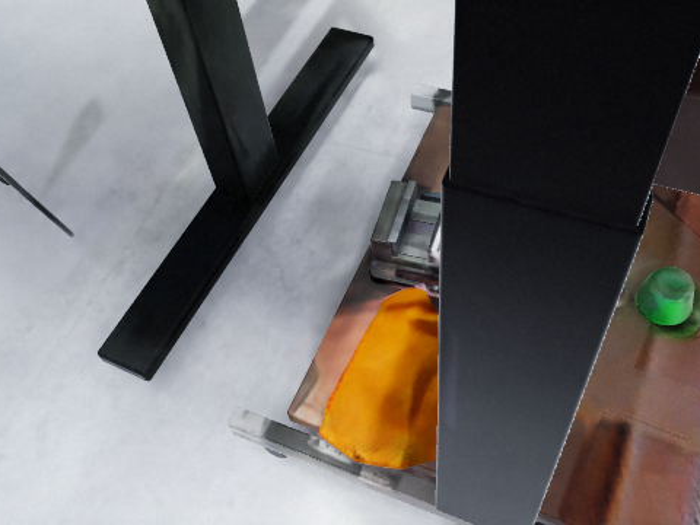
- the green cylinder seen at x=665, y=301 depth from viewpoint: 79.9 cm
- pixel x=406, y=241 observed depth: 87.6 cm
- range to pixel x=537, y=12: 25.7 cm
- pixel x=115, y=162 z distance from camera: 110.2 cm
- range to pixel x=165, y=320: 88.9 cm
